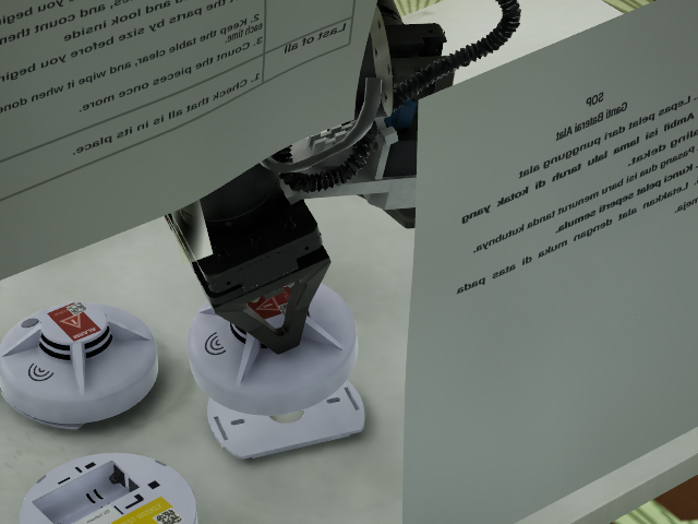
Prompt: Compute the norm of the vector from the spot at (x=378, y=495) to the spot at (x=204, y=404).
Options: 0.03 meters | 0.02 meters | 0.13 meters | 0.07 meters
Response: 0.13 meters

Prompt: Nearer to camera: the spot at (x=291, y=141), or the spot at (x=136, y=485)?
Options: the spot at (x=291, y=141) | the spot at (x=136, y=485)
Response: the spot at (x=291, y=141)

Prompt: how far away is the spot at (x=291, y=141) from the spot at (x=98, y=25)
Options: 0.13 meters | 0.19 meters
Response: 0.13 meters

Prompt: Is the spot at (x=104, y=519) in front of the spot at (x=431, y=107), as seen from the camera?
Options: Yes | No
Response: No

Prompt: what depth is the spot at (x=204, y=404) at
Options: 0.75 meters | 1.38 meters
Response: 1.38 meters

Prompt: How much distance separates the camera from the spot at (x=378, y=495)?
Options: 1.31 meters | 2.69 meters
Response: 1.31 meters

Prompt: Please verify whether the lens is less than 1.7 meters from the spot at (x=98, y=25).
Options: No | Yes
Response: Yes

